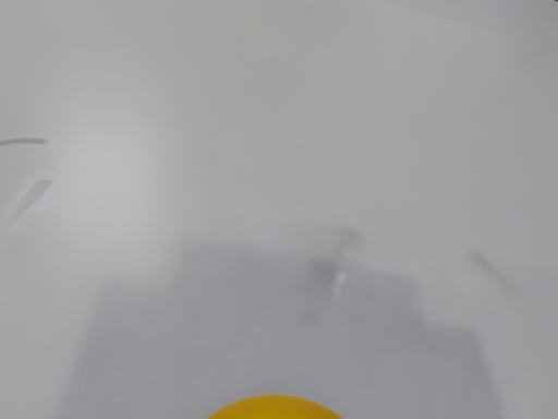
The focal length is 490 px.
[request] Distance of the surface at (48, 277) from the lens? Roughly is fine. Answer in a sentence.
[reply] I'd estimate 17 cm.
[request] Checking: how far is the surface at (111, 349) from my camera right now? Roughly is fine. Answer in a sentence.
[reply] Its depth is about 16 cm.
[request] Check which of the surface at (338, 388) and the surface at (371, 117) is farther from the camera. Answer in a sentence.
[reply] The surface at (371, 117) is deeper.
